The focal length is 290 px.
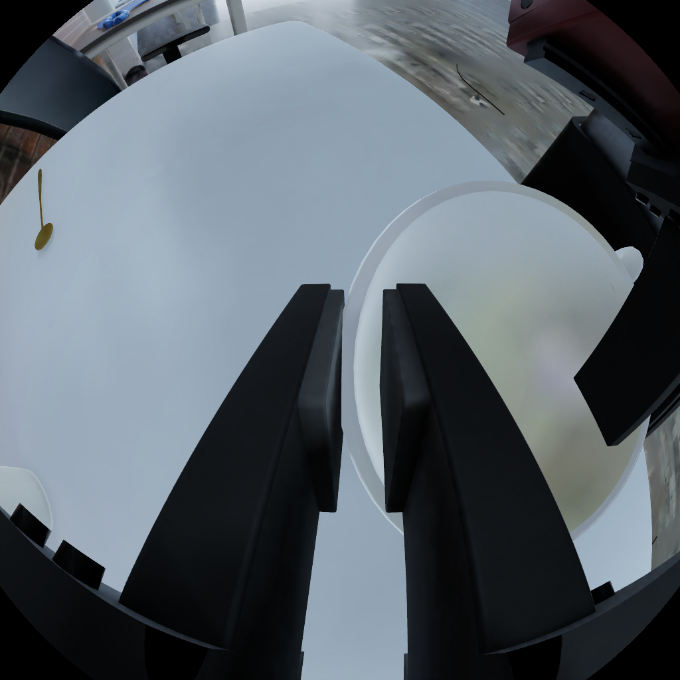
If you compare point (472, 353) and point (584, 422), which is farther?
point (584, 422)

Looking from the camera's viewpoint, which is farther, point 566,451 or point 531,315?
point 531,315

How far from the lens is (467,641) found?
0.39 inches

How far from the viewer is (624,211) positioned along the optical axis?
0.468 feet

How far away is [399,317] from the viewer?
0.157 feet

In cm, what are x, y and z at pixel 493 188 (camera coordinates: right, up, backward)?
(4.1, 4.0, -6.2)

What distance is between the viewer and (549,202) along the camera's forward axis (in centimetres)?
6.2

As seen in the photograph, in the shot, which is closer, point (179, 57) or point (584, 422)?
point (584, 422)

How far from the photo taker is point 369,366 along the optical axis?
0.108 meters

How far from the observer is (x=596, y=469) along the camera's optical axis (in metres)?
0.060

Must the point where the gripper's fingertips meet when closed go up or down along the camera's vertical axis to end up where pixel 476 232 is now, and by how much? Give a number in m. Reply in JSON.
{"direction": "up", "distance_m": 0.036}

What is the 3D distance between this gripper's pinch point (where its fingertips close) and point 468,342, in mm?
73

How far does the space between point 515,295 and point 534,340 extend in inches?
0.91

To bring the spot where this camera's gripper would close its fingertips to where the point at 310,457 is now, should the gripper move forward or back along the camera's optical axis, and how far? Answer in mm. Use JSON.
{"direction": "back", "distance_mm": 33}

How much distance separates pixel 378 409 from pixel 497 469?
3.59 inches

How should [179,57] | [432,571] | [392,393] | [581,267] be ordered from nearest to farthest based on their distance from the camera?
1. [432,571]
2. [392,393]
3. [581,267]
4. [179,57]

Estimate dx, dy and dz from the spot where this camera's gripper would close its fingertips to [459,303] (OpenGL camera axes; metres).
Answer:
(0.047, 0.016, -0.052)

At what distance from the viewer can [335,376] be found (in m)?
0.042

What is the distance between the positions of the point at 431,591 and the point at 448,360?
0.027 m

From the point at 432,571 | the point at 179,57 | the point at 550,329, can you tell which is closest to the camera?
the point at 432,571

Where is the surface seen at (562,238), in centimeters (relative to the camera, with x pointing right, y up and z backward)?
(7.3, 3.3, -7.1)

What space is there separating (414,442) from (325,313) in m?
0.027

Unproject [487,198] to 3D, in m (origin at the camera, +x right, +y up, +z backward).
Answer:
(0.041, 0.039, -0.066)

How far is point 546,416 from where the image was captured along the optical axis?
9.9 centimetres

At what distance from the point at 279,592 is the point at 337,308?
0.145ft

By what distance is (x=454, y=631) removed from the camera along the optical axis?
0.040ft

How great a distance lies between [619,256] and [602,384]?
2.33 inches
